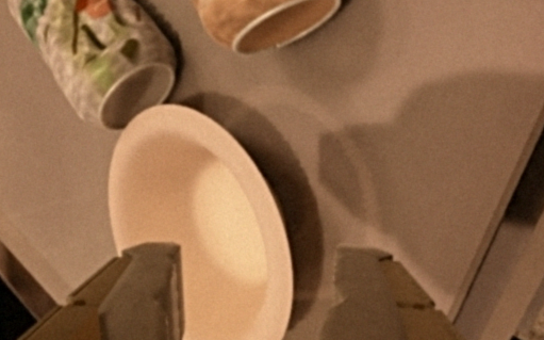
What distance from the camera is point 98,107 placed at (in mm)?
321

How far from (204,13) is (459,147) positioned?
0.384 feet

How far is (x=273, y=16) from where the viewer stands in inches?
10.20

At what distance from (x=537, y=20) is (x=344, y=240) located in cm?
13.7

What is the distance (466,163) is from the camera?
0.245m

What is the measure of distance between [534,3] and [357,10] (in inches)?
3.02

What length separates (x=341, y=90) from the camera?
0.278 meters

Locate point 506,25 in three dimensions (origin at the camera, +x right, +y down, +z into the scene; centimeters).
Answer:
(8.7, -5.4, 22.0)

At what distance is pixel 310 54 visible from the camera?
28.5cm

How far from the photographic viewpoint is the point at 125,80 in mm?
324

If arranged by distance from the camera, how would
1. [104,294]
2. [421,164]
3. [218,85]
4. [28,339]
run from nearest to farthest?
[28,339]
[104,294]
[421,164]
[218,85]

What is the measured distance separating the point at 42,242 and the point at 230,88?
29.3 cm

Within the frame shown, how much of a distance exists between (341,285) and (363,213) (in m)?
0.154

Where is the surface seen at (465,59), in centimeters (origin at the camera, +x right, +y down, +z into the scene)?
(7.6, -4.4, 23.4)

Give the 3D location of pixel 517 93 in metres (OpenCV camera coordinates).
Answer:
(0.092, -0.029, 0.223)

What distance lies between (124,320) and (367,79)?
0.178m

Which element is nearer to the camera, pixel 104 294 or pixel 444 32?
pixel 104 294

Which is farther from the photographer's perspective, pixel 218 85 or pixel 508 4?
pixel 218 85

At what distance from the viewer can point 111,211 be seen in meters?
0.364

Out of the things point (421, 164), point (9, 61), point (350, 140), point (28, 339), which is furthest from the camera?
point (9, 61)

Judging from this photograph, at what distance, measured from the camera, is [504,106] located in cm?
22.8

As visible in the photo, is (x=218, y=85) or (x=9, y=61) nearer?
(x=218, y=85)

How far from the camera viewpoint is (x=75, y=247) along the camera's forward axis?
1.626 feet
